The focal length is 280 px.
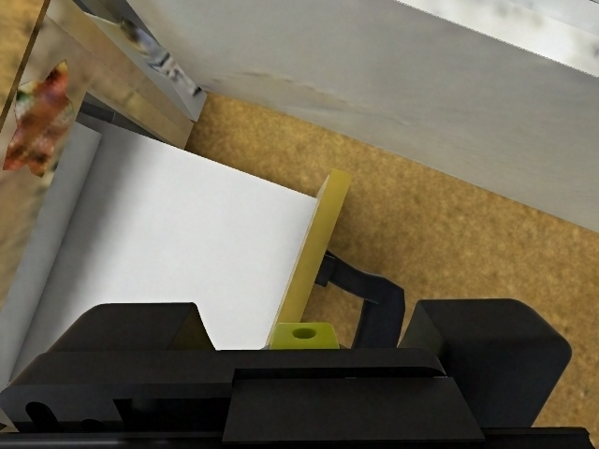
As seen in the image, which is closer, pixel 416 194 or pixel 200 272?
pixel 200 272

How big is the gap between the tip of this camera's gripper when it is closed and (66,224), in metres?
0.262

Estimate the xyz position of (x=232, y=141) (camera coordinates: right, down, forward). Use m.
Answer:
(-0.091, -0.113, 0.385)

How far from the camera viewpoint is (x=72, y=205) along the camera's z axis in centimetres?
26.9

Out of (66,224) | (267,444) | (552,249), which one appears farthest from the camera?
(552,249)

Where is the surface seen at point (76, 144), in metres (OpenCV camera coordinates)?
(-0.197, -0.071, 0.249)

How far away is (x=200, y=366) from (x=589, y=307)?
1.786 ft

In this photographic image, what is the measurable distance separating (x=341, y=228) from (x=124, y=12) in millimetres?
320

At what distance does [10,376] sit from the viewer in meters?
0.269

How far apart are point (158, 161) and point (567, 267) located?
528 mm

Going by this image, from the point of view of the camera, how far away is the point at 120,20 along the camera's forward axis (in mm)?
254

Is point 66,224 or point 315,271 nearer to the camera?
point 315,271

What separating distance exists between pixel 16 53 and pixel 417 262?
0.419m

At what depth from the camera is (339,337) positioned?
0.387 m

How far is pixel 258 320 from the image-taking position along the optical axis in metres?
0.272

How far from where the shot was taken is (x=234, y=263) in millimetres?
272

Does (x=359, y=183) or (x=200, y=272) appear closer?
(x=200, y=272)

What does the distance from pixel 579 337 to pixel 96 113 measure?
0.652 m

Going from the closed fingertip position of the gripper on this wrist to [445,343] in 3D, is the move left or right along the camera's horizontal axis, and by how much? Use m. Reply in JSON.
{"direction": "right", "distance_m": 0.021}

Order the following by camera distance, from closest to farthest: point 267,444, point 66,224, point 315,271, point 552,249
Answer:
point 267,444 → point 315,271 → point 66,224 → point 552,249

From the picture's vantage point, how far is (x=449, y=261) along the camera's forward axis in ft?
1.264

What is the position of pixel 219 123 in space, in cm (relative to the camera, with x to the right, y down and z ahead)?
(-10.9, -13.7, 38.5)

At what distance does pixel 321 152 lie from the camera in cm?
38.5

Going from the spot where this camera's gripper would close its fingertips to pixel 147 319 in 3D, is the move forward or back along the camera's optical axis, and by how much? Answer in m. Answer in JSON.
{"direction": "back", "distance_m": 0.106}

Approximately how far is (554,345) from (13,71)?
249 mm

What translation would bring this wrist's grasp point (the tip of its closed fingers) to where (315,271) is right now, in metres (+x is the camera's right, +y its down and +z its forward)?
(0.011, -0.033, 0.057)

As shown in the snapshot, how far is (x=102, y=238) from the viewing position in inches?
10.69
